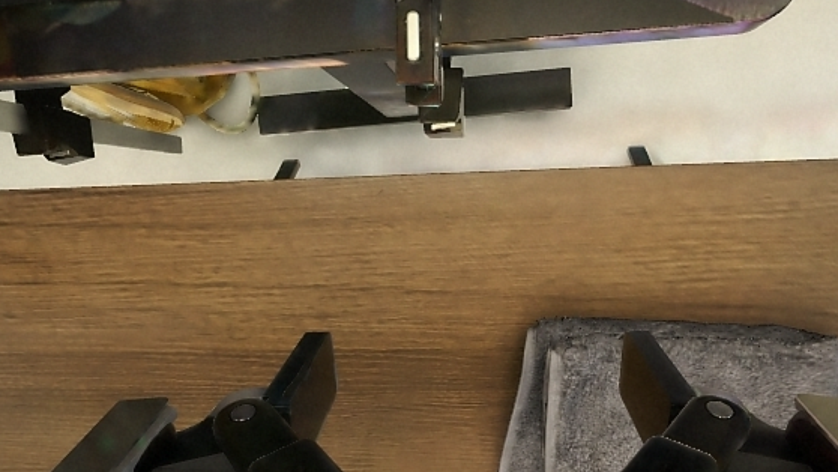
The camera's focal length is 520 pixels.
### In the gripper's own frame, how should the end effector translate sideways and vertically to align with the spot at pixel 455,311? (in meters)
left by 0.010 m / down by 0.054 m

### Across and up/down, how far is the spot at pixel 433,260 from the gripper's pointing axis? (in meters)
left by 0.023 m / down by 0.023 m

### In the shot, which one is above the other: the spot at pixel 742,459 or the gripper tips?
the gripper tips

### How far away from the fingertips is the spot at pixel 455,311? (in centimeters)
15.3 cm

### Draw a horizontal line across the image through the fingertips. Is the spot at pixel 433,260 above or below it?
above

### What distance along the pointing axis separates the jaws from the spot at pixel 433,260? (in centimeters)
14.9 cm

